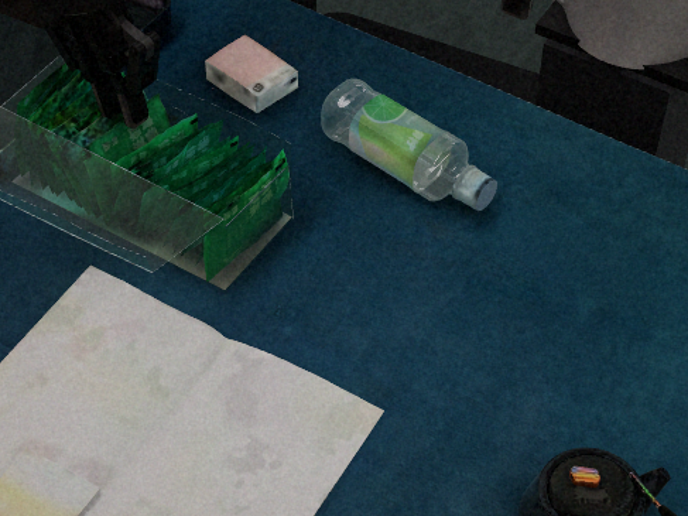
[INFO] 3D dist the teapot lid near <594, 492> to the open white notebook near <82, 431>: 1.3 feet
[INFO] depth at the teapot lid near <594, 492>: 3.7 feet
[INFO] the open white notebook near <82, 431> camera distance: 4.0 feet
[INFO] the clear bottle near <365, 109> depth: 4.6 feet
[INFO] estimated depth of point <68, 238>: 4.4 feet
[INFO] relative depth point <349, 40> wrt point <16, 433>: 1.1 feet
